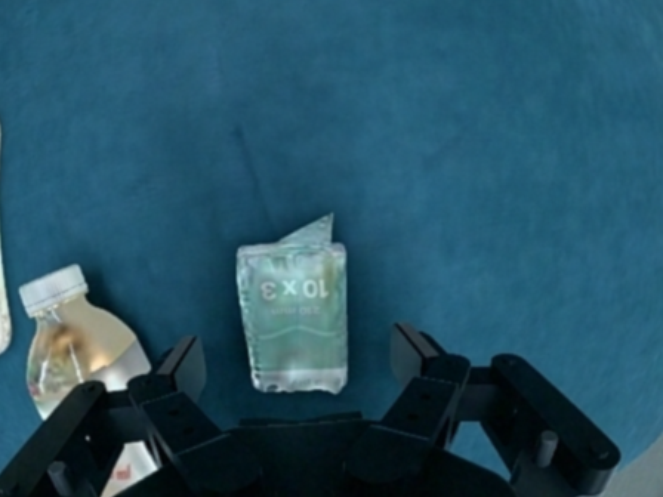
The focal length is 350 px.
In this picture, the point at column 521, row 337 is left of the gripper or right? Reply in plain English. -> Relative to my fingers, the point at column 521, row 337 is on my right.
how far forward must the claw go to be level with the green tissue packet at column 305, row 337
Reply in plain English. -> Along the gripper's pointing direction, the green tissue packet lies ahead of the fingertips by 17 mm.
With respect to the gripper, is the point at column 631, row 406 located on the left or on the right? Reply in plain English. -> The side of the gripper that the point at column 631, row 406 is on is the right.
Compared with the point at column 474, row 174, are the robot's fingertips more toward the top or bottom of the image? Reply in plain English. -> The robot's fingertips are nearer the bottom of the image than the point at column 474, row 174.
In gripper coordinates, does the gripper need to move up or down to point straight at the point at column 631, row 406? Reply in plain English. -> For pointing at the point at column 631, row 406, the required vertical shift in gripper coordinates is down.
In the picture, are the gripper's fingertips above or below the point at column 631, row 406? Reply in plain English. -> The gripper's fingertips appear above the point at column 631, row 406 in the picture.
